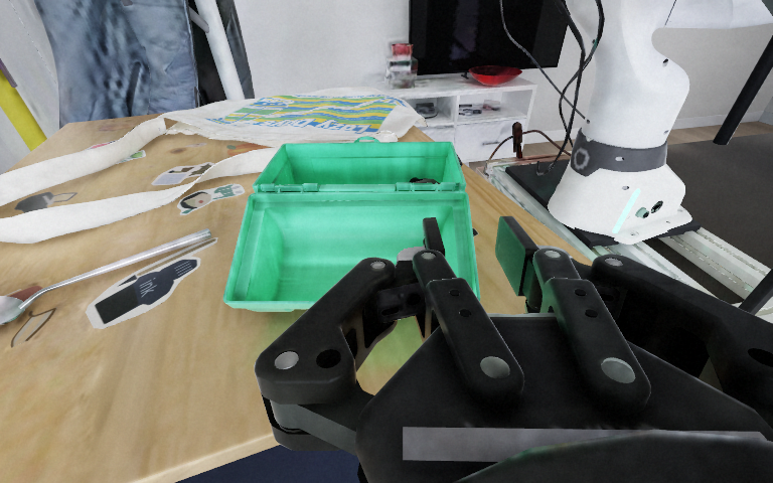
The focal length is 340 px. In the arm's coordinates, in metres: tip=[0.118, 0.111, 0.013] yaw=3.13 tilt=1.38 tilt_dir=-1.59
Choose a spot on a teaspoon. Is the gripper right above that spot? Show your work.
Teaspoon: pixel (6, 308)
Going straight down, the gripper lands at: (458, 289)
Error right in the image ~ -0.285 m
Error up in the image ~ 0.004 m
Image right, in the arm's axes = (cos(yaw), sin(yaw)) = (cos(3.13), sin(3.13)) = (-1.000, 0.012)
Image up, in the arm's axes = (-sin(yaw), cos(yaw)) = (-0.012, -1.000)
Move = error right * image right + error up * image up = -0.285 * (-1.000, 0.012) + 0.004 * (-0.012, -1.000) = (0.285, -0.007) m
Goal = tip + move = (0.118, 0.111) + (0.285, -0.007) = (0.403, 0.104) m
Length of the move = sqrt(0.285**2 + (-0.007)**2) = 0.285 m
Lined up (within 0.02 m)? 0.285 >= 0.02, so no
